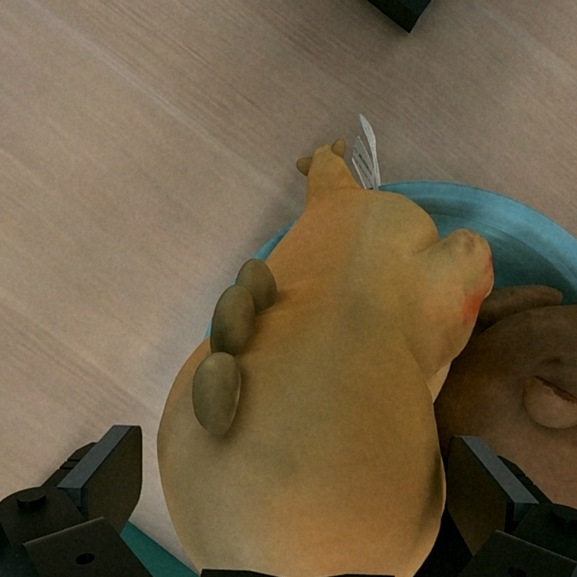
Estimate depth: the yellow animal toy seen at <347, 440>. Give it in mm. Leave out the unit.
121
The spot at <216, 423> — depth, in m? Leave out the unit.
0.122
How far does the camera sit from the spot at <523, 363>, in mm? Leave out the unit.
204
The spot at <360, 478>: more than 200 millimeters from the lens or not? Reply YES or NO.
NO
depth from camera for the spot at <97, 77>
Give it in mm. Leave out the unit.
340
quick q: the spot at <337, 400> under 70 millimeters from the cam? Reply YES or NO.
NO
